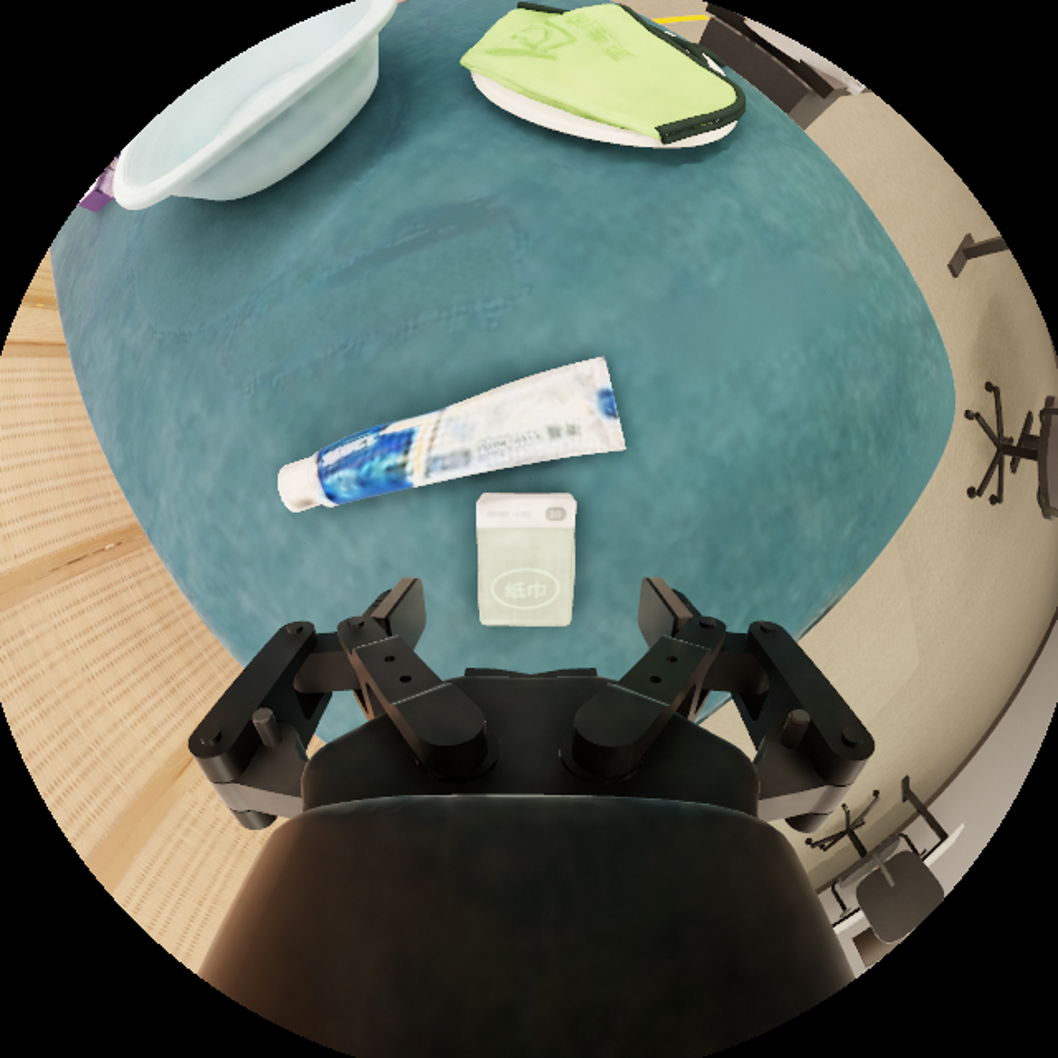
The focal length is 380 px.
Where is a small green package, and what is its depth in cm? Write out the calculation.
Position in the image: (511, 536)
Edge pixels: (478, 559), (574, 559)
Apparent span = 574 - 478 = 96 px
Real span ≈ 5.3 cm
Depth = focal length * real span / apparent span = 380 * 5.3 / 96 = 21.0 cm
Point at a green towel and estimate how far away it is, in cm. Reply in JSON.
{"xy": [595, 100], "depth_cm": 13.4}
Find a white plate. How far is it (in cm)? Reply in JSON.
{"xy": [503, 96], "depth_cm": 13.5}
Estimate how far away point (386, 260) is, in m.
0.19
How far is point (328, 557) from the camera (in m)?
0.23
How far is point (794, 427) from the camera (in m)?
0.21
